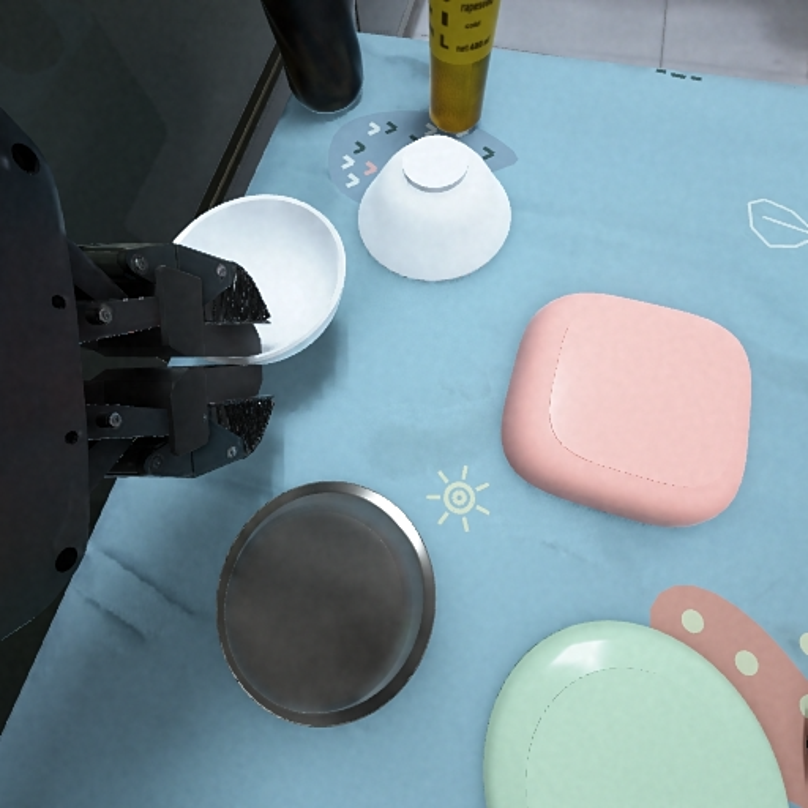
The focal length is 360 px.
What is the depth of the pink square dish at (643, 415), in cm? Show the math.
Real span: about 12.2 cm
Opposite edges: (605, 510), (657, 304)
Span in pixels = sqrt((657 - 605)^2 + (510 - 304)^2) = 212 px
Depth = focal length * real span / span in pixels = 360 * 12.2 / 212 = 20.7 cm
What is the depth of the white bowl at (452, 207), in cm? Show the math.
Real span: about 9.1 cm
Opposite edges: (385, 165), (484, 265)
Span in pixels = sqrt((484 - 385)^2 + (265 - 165)^2) = 141 px
Depth = focal length * real span / span in pixels = 360 * 9.1 / 141 = 23.2 cm
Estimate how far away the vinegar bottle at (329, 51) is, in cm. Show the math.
Real span: about 5.7 cm
Opposite edges: (282, 58), (359, 48)
Span in pixels = sqrt((359 - 282)^2 + (58 - 48)^2) = 78 px
Depth = focal length * real span / span in pixels = 360 * 5.7 / 78 = 26.3 cm
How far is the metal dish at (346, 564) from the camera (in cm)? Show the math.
Real span: about 12.1 cm
Opposite edges: (216, 604), (435, 604)
Span in pixels = 435 - 216 = 219 px
Depth = focal length * real span / span in pixels = 360 * 12.1 / 219 = 19.9 cm
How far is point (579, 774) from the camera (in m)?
0.167
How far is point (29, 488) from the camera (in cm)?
5.9
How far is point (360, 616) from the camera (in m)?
0.180
